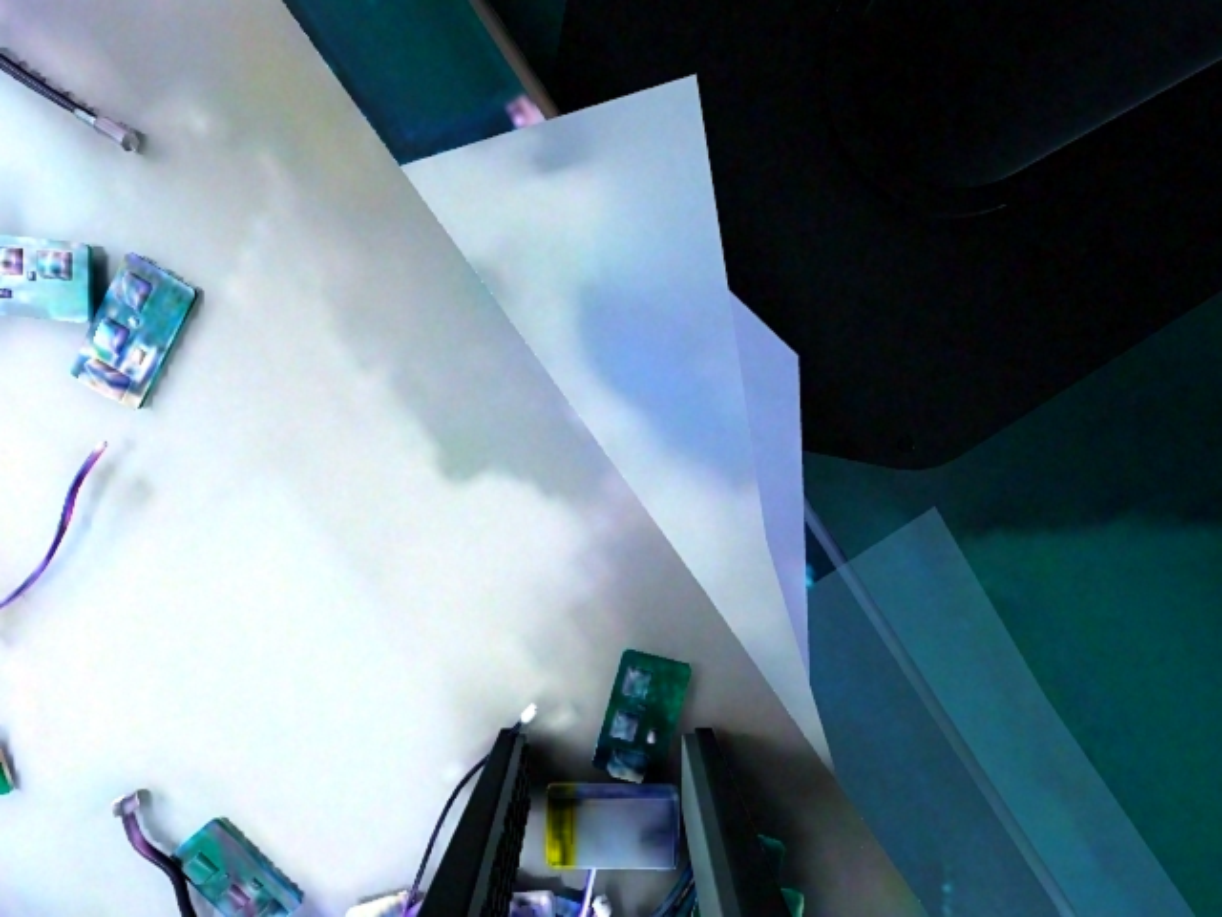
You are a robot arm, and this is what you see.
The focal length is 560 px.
Q1. Longest side of the battery seen at column 617, row 810 — how long? Report lengths in centimetres. Digits only.
A1. 3.3

Q2. Can you estimate how wide the loose green board seen at column 123, row 327 actually is? Report lengths in centimetres. Digits only.
A2. 1.8

Q3. how wide the battery seen at column 617, row 810 is? Report lengths in centimetres. Digits only.
A3. 2.2

Q4. Distance of the loose green board seen at column 123, row 327 from the lens? Report lengths in centimetres. Digits only.
A4. 12.8

Q5. gripper aperture needed for the short board seen at column 638, row 738? Report lengths in centimetres. Digits only.
A5. 1.8

